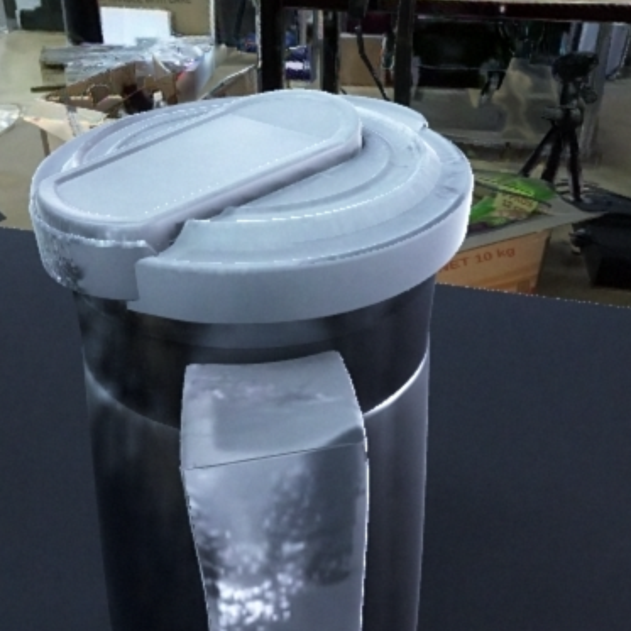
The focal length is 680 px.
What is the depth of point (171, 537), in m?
0.142
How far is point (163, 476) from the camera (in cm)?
13.5
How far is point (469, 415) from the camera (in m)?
0.412
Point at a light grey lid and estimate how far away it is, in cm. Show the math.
Position in the image: (105, 208)
Edge pixels: (35, 237), (473, 182)
Size in the image = sqrt((473 - 35)^2 + (237 - 182)^2) = 441 px
Physical size: about 7.8 cm
Distance from the camera = focal length * physical size / size in the image = 680 * 7.8 / 441 = 12.0 cm
